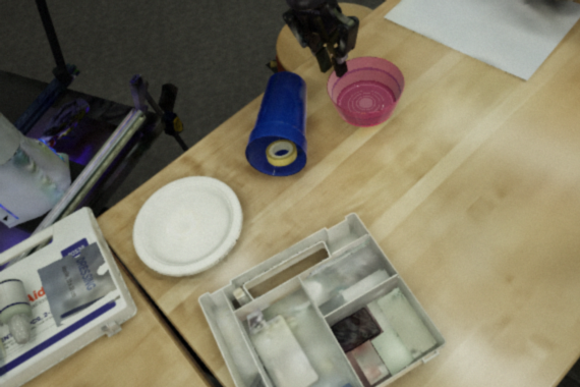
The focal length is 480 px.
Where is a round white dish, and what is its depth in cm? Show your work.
Position in the image: (212, 227)
Opposite edges: (136, 251), (238, 200)
Apparent size = √((238 − 136)² + (251 − 200)²) = 114 px
Real size ≈ 15.4 cm
Depth = focal length × real size / apparent size = 480 × 15.4 / 114 = 64.8 cm
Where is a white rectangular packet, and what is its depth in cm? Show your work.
Position in the image: (278, 341)
Opposite edges: (265, 368), (301, 346)
Apparent size = √((301 − 265)² + (368 − 346)²) = 42 px
Real size ≈ 4.8 cm
Depth = focal length × real size / apparent size = 480 × 4.8 / 42 = 54.9 cm
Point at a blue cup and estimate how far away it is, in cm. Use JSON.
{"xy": [284, 115], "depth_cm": 67.5}
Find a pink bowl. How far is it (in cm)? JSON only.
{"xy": [370, 91], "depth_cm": 78.2}
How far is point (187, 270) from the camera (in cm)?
62.4
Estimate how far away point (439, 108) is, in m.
0.754
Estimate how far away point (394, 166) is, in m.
0.706
